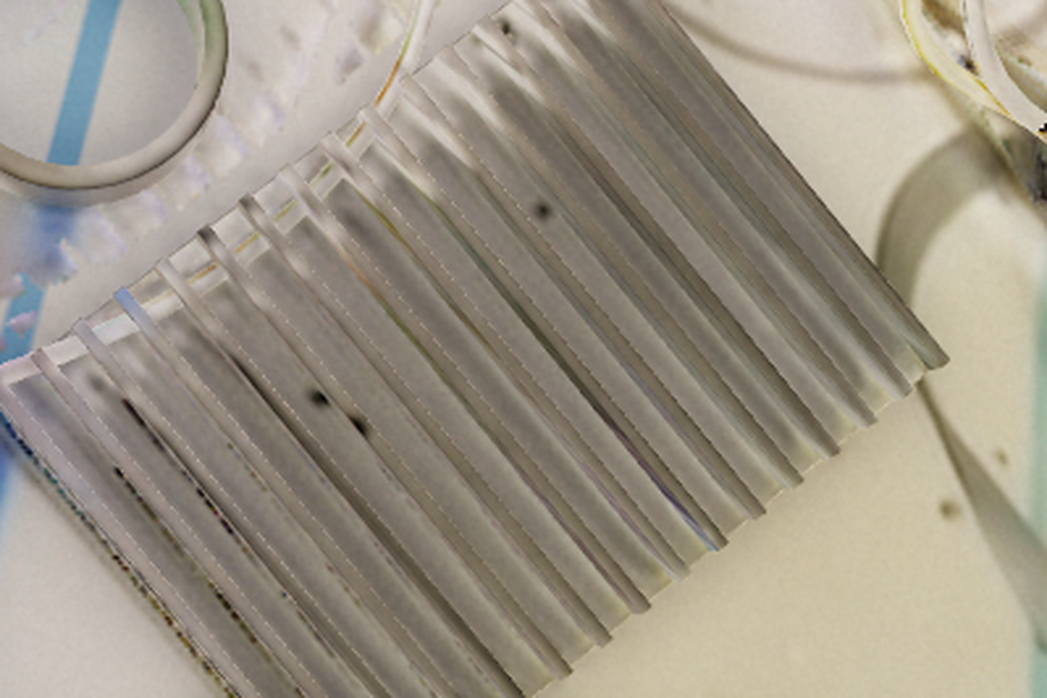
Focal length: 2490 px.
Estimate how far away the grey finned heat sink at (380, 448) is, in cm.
40.8
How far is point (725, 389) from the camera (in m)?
0.41
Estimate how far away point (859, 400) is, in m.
0.41
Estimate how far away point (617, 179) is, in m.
0.41
